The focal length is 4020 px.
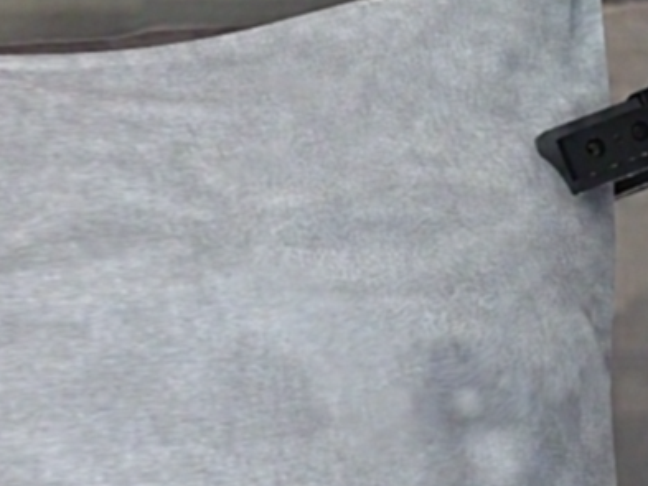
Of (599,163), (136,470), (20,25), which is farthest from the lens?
(20,25)

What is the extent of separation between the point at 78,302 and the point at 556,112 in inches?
7.54

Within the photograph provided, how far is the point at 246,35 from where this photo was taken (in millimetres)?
1262

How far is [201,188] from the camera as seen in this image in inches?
46.43

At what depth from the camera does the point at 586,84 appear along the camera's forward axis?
1272mm

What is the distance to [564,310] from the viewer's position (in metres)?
1.210

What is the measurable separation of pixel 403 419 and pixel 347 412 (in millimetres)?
18

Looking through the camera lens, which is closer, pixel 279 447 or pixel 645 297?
pixel 279 447

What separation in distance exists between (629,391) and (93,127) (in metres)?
0.295

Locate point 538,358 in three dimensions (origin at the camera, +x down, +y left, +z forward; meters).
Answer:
(0.034, -0.064, 1.196)

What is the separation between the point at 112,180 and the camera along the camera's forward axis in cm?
117.2

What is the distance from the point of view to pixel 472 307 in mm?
1188

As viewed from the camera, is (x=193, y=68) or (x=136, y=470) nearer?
(x=136, y=470)

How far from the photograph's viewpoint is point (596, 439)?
47.51 inches

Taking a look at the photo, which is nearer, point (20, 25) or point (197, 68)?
point (197, 68)

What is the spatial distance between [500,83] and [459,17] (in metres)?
0.025

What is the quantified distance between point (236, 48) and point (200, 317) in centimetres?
13.0

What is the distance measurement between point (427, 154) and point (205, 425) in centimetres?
13.0

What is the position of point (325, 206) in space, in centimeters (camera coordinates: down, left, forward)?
(-1.1, 0.0, 118.6)

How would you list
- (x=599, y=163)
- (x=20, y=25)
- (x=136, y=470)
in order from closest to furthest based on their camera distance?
1. (x=136, y=470)
2. (x=599, y=163)
3. (x=20, y=25)

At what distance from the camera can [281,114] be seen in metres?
1.221

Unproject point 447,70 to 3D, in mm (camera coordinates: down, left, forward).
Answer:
(-54, -38, 1251)

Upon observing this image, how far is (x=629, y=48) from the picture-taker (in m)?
1.457
